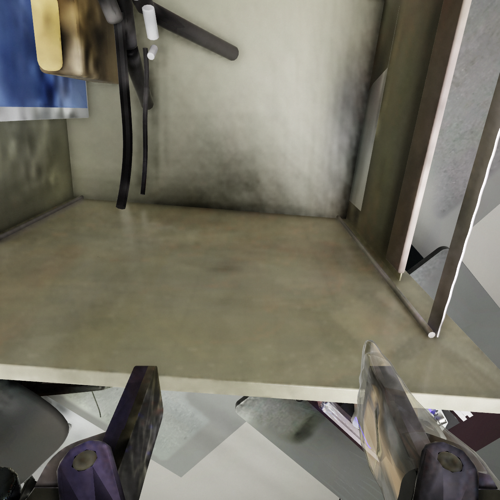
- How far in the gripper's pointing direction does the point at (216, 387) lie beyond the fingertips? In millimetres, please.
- 16 millimetres
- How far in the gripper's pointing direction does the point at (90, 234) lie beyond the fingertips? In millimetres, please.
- 188 millimetres
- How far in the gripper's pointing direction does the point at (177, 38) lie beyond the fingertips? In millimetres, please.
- 315 millimetres
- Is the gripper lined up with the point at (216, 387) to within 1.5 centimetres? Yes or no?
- No
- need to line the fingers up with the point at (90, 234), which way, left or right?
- Left
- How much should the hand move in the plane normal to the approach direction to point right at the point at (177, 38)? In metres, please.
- Left: 0.077 metres, then up: 0.143 metres
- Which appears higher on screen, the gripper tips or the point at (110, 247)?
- The point at (110, 247)
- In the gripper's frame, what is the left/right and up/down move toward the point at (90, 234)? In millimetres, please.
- Left: 143 millimetres, then down: 22 millimetres
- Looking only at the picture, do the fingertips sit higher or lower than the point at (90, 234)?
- Lower
